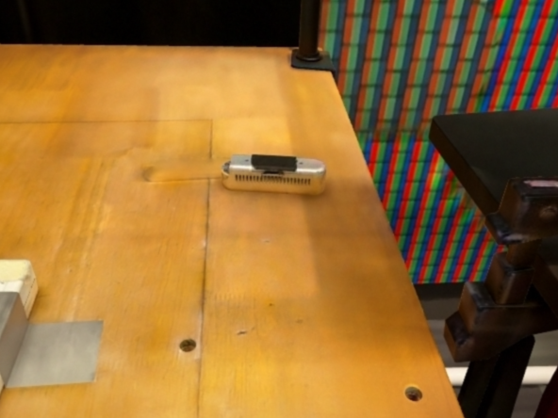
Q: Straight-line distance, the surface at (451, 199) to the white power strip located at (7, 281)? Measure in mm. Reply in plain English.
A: The white power strip located at (7, 281) lies at a distance from the surface at (451, 199) of about 946 mm.
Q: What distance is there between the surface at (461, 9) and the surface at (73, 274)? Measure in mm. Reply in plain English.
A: Measured in 3D, the distance from the surface at (461, 9) to the surface at (73, 274) is 756 mm.
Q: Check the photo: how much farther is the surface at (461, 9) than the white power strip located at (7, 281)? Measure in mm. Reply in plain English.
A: The range offset of the surface at (461, 9) beyond the white power strip located at (7, 281) is 558 mm.
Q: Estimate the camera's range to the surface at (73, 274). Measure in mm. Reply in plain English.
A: The surface at (73, 274) lies at roughly 383 mm from the camera.
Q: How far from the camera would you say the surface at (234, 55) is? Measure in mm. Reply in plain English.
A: Relative to the camera, the surface at (234, 55) sits at a depth of 733 mm.
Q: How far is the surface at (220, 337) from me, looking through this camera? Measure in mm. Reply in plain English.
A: The surface at (220, 337) appears at a camera distance of 342 mm.
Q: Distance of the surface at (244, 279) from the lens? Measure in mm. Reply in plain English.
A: The distance from the camera to the surface at (244, 279) comes out to 385 mm.
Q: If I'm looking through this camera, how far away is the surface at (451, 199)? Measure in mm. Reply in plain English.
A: The image puts the surface at (451, 199) at a depth of 1133 mm.
